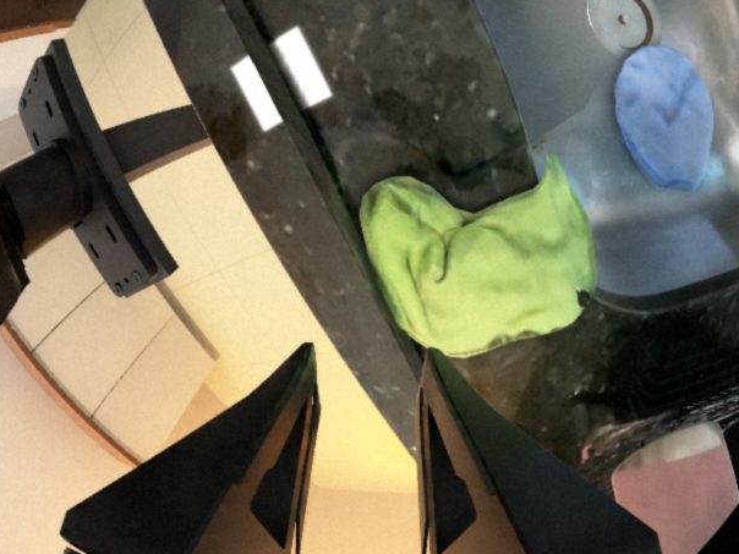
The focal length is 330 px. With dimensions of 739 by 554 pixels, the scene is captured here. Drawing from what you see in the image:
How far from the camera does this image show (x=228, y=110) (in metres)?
0.143

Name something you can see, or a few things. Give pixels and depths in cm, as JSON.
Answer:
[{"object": "green cloth", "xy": [527, 278], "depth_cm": 17.4}, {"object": "blue cloth", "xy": [651, 93], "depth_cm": 18.3}]

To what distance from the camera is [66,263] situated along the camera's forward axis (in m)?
1.091

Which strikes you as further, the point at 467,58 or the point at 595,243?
the point at 595,243

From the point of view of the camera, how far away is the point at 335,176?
0.172 meters

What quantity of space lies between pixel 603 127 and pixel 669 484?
0.287 m

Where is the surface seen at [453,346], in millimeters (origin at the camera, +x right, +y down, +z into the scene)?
(56, 47, 214)

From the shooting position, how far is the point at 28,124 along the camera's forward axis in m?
0.142

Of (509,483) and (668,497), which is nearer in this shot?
(509,483)

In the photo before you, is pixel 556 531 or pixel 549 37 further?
pixel 549 37

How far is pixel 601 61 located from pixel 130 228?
40.1 centimetres

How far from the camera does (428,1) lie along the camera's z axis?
0.112 m

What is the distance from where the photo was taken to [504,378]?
22.9cm

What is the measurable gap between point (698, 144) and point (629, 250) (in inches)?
5.35

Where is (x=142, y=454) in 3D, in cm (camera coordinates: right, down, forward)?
(-111.7, 86.9, 119.9)

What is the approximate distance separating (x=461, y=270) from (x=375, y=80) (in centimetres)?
11.0

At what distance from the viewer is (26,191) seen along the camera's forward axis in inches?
4.53

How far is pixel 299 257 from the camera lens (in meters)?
0.185
